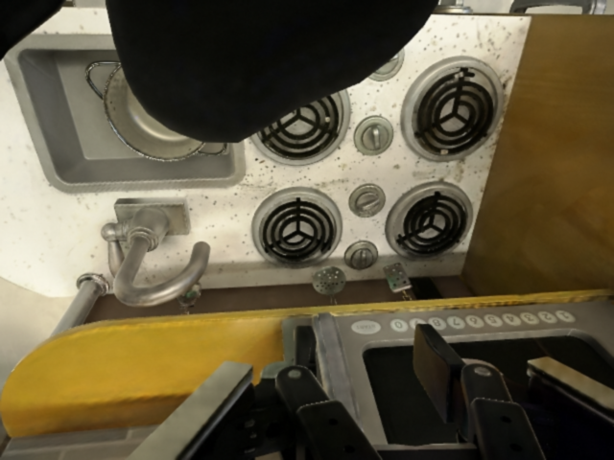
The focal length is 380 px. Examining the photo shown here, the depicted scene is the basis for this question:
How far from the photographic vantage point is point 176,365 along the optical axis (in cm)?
33.8

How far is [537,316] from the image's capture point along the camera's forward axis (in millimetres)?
330

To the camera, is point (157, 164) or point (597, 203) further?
point (157, 164)

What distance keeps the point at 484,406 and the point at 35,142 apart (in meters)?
0.55

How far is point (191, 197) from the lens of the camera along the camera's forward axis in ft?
1.71

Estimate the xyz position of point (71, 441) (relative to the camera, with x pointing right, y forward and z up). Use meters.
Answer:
(-0.224, 0.361, -0.201)

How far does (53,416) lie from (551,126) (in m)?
0.59

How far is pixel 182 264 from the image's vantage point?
574 mm

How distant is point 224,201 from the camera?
530 millimetres

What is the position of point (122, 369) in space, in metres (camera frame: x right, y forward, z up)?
(-0.162, 0.333, -0.122)

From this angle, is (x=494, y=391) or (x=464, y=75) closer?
(x=494, y=391)

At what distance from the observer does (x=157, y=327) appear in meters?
0.31

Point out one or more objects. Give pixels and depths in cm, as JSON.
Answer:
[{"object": "tap spout", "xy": [127, 275], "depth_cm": 39.7}, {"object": "stove knob", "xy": [377, 141], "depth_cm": 48.9}, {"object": "faucet", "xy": [156, 221], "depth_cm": 48.2}, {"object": "tap lever", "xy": [107, 235], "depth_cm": 47.8}, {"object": "metal utensil", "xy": [318, 278], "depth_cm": 53.0}]

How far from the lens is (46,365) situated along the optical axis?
321mm

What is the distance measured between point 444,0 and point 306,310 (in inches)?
17.23

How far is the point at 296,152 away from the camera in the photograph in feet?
1.62

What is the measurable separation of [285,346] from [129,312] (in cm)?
35.2

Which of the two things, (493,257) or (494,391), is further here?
(493,257)
